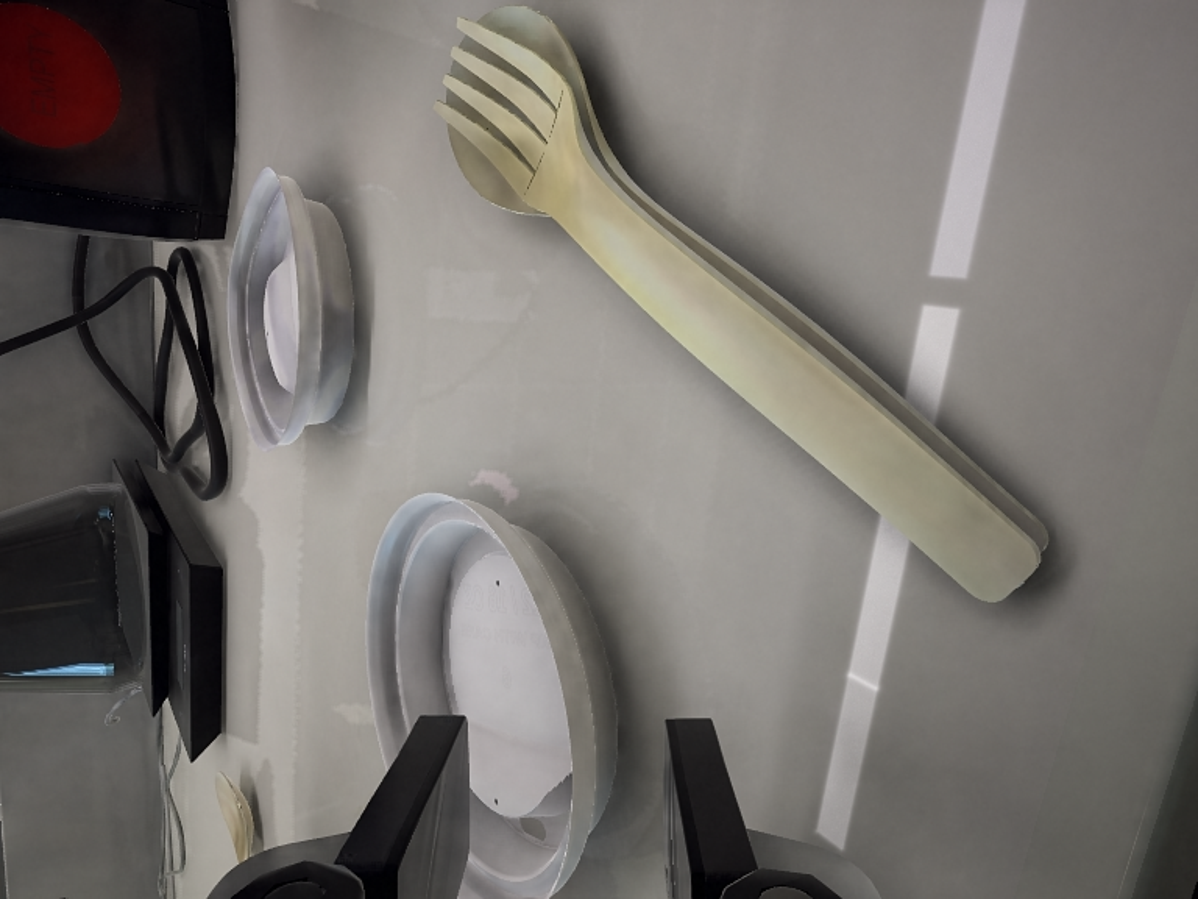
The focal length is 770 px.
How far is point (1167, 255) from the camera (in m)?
0.079
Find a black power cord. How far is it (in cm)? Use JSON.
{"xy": [202, 356], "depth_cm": 39.0}
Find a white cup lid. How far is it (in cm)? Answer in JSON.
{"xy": [273, 326], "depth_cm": 28.5}
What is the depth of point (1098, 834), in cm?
8.6
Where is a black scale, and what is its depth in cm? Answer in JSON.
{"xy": [177, 598], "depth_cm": 42.0}
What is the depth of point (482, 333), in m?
0.185
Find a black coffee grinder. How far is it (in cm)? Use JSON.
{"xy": [220, 147], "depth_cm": 33.8}
